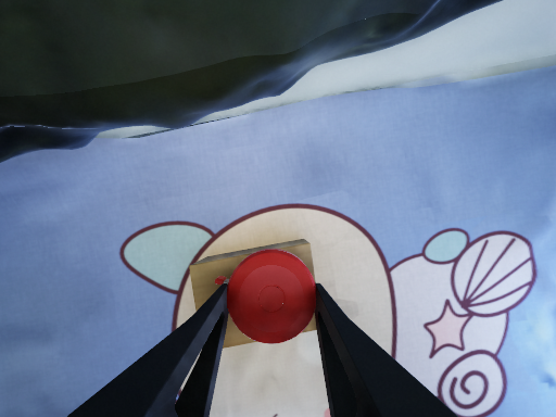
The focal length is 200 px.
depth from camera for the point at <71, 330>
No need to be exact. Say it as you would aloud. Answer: Eighteen centimetres.
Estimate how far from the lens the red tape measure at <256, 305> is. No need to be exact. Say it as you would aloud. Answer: Eleven centimetres.
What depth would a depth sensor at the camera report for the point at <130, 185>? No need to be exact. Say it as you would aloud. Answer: Eighteen centimetres.
